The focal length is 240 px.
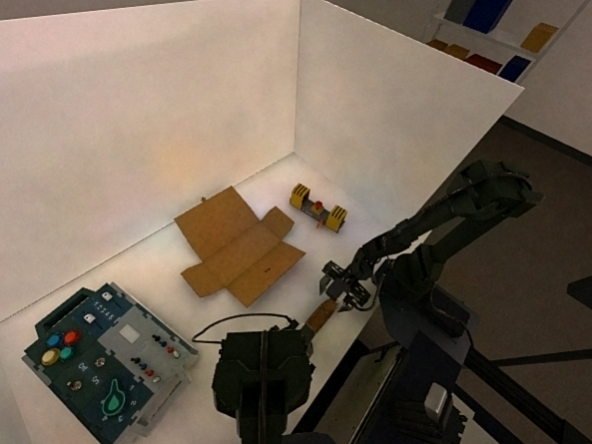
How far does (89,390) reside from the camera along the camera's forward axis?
551mm

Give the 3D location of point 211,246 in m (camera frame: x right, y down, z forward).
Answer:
(-0.295, 0.087, 0.845)

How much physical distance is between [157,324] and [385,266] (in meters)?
0.675

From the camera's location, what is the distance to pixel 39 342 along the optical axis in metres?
0.591

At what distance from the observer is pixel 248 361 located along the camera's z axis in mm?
257

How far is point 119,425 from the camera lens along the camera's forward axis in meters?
0.524

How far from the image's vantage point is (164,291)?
76.0 cm

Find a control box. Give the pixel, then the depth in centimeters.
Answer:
(118,398), 53.2 centimeters

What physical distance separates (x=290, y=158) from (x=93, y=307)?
90.3cm

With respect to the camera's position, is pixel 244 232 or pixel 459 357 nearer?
pixel 459 357

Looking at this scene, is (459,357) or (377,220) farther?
(377,220)

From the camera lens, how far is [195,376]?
648mm

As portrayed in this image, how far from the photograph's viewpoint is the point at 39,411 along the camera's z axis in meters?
0.584

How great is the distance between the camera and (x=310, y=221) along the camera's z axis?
969 millimetres

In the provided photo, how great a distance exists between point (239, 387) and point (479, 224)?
19.56 inches

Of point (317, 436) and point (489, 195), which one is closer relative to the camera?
point (489, 195)

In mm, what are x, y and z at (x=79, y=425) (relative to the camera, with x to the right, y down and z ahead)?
(-500, 470, 577)

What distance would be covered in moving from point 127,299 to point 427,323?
0.840 m

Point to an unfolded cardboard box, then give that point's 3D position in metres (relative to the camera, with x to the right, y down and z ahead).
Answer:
[234, 260], at (-0.213, 0.135, 0.837)
